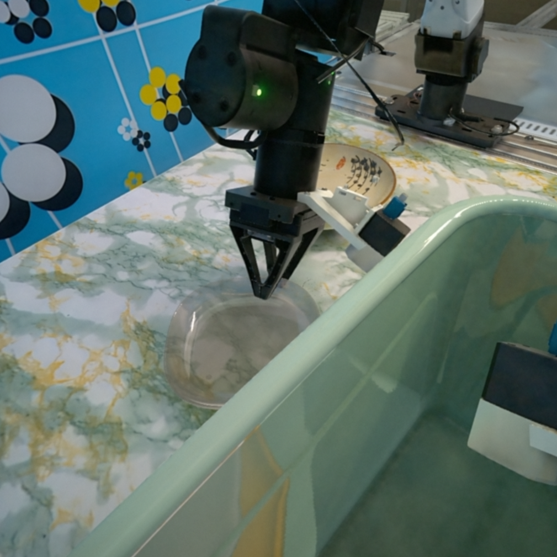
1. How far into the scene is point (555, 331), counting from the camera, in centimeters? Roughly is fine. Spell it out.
Sixteen centimetres
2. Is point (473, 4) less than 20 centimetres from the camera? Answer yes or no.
No
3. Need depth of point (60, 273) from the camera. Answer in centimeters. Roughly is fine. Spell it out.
Forty-seven centimetres
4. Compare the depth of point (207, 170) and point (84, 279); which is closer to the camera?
Point (84, 279)
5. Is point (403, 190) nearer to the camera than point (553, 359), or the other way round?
Point (553, 359)
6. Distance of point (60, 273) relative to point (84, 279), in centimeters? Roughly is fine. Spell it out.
Three centimetres
